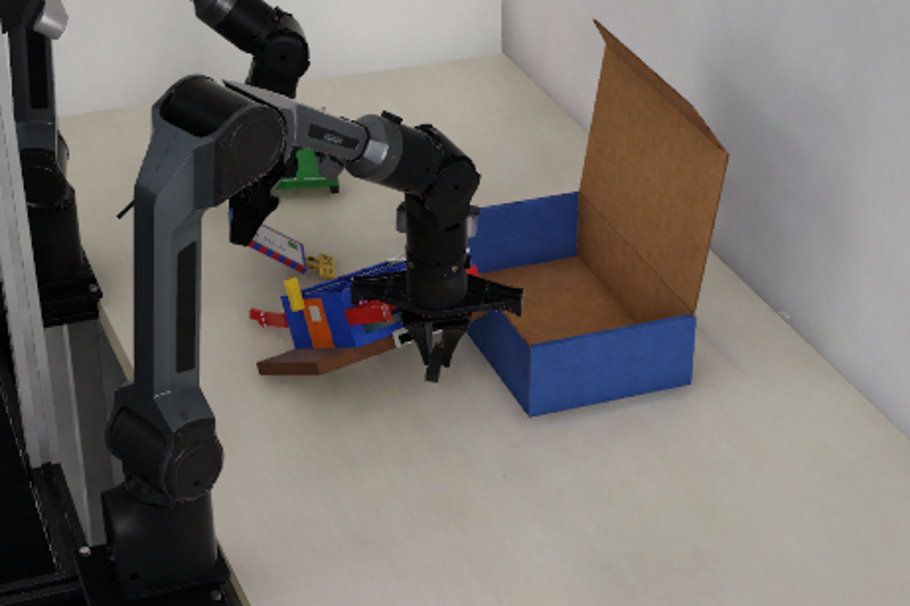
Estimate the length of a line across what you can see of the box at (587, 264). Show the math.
Actual size ≈ 40.5 cm
Edge pixels: (563, 410), (624, 45)
Apparent size = √((624 - 563)² + (410 - 45)²) = 370 px
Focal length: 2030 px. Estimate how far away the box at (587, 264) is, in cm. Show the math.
Depth = focal length × actual size / apparent size = 2030 × 40.5 / 370 = 222.2 cm
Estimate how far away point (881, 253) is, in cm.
202.3
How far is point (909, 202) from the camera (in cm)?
195.8
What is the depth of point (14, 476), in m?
1.988
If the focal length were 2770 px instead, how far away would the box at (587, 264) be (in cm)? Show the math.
Depth = focal length × actual size / apparent size = 2770 × 40.5 / 370 = 303.2 cm
